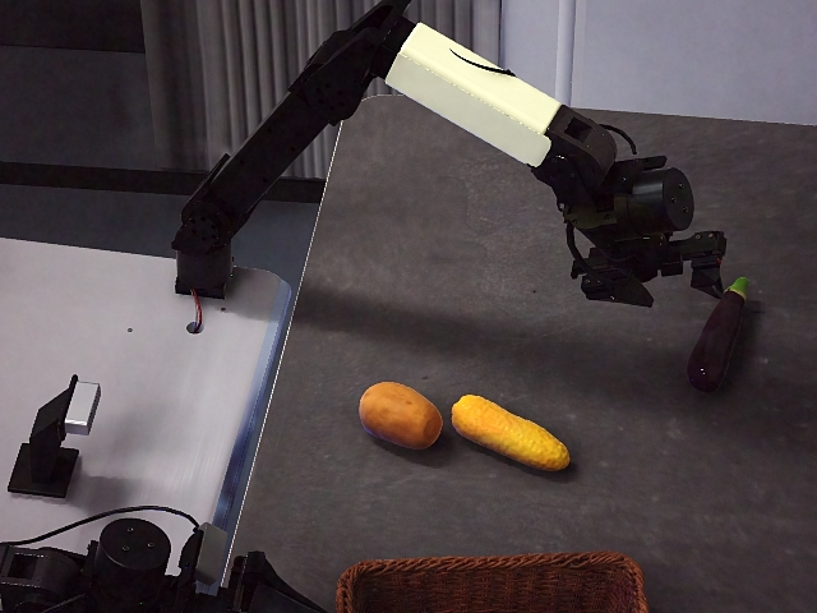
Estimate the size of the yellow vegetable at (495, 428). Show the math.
True size ≈ 13.3 cm
Endpoints: (453, 407), (567, 464)
Size in the image = √((567 - 453)² + (464 - 407)²) = 127 px
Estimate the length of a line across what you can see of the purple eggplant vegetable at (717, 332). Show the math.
True size ≈ 3.7 cm
Endpoints: (703, 328), (736, 339)
Size in the image = √((736 - 703)² + (339 - 328)²) = 35 px
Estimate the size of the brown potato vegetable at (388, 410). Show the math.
True size ≈ 9.1 cm
Endpoints: (359, 400), (441, 429)
Size in the image = √((441 - 359)² + (429 - 400)²) = 87 px
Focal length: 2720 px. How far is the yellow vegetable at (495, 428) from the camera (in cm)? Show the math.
Distance from the camera = focal length · true size / size in the image = 2720 · 13.3 / 127 = 284.9 cm
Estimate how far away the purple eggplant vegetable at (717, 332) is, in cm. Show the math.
Distance from the camera = focal length · true size / size in the image = 2720 · 3.7 / 35 = 287.5 cm
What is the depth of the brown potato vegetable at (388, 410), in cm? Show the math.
Distance from the camera = focal length · true size / size in the image = 2720 · 9.1 / 87 = 284.5 cm
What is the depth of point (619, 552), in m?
2.681
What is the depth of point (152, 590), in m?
2.375
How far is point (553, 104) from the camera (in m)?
2.658
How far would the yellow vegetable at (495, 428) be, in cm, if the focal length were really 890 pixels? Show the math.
Distance from the camera = focal length · true size / size in the image = 890 · 13.3 / 127 = 93.2 cm
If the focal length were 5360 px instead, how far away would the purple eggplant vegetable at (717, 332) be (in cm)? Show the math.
Distance from the camera = focal length · true size / size in the image = 5360 · 3.7 / 35 = 566.6 cm
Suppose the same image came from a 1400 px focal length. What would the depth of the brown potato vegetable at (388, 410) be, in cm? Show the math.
Distance from the camera = focal length · true size / size in the image = 1400 · 9.1 / 87 = 146.4 cm
